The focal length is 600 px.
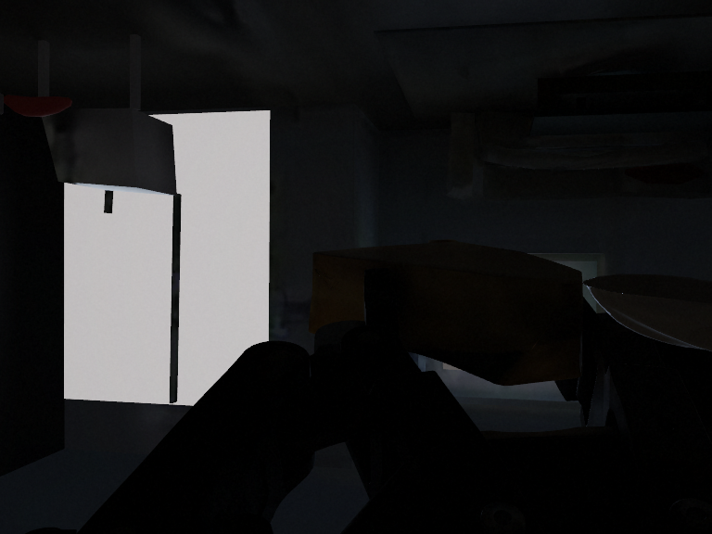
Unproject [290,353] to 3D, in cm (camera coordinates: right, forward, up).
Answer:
(-1.3, 12.2, -1.7)

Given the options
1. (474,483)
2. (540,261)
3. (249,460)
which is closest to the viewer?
(474,483)

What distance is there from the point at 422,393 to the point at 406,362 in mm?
17

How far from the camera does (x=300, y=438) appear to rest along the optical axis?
12.2cm

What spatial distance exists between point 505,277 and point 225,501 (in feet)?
0.227

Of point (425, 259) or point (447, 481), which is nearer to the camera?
point (447, 481)

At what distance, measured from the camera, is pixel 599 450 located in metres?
0.096

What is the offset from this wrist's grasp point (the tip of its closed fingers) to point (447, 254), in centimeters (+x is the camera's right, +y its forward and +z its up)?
(-0.1, 0.8, 1.3)

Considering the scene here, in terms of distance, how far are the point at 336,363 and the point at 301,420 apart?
0.045 ft

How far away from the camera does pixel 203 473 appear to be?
0.091 meters

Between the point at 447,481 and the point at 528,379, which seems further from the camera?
the point at 528,379

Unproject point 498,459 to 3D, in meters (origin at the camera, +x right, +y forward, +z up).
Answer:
(0.020, 0.085, -0.028)

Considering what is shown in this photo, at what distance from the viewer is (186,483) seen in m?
0.088

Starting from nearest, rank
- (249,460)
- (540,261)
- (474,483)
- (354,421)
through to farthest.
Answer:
1. (474,483)
2. (249,460)
3. (354,421)
4. (540,261)

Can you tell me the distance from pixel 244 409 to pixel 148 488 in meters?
0.021

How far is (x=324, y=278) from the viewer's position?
0.658 feet

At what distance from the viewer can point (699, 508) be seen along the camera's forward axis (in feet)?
0.246

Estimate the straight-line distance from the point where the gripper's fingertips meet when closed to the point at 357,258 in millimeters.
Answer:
32

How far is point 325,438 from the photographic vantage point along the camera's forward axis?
0.124 meters

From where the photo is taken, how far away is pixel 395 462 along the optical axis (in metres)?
0.105

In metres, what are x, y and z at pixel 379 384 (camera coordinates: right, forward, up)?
(0.004, 0.103, -0.020)

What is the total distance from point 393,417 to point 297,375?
28mm

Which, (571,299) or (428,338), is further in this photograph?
(428,338)

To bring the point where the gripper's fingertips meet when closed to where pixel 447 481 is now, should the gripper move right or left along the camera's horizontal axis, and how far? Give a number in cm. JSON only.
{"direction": "left", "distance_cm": 1.7}

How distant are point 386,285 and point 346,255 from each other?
3.7 cm

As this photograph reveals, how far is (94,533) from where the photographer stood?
8.1cm
